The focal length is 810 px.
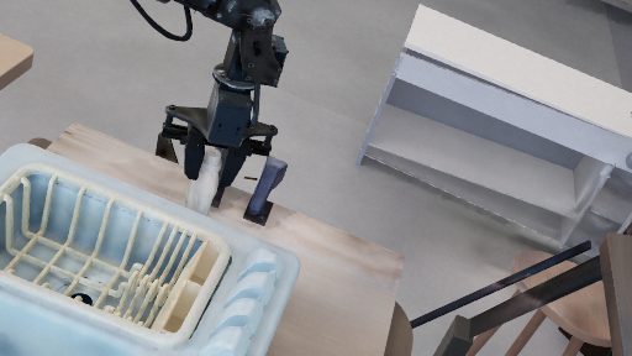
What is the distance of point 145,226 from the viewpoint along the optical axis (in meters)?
0.67

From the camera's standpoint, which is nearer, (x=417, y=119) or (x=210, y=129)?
(x=210, y=129)

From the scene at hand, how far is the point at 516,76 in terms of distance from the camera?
2133 mm

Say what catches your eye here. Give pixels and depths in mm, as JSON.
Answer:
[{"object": "blue clamp", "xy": [277, 172], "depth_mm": 841}, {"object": "yellow dish rack", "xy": [185, 299], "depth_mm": 623}]

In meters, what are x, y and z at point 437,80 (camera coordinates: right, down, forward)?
(0.317, -0.253, 2.121)

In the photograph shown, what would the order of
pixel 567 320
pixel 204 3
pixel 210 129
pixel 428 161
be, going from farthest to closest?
pixel 428 161
pixel 567 320
pixel 210 129
pixel 204 3

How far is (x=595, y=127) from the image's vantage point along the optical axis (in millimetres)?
2088

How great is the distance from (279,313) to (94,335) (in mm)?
141

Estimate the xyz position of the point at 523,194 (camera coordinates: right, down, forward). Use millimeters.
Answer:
(578, 46, 2263)

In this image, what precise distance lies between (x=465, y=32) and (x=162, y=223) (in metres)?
1.74

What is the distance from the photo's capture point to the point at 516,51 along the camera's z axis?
7.454 feet

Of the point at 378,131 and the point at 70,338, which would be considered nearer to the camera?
the point at 70,338

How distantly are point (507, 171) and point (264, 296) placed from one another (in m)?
1.83

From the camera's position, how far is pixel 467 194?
2304 mm

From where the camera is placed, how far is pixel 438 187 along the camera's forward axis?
2.29 m

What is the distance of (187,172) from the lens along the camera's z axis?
0.72m

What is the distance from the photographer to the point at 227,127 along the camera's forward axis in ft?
2.18

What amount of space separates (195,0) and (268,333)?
0.837 ft
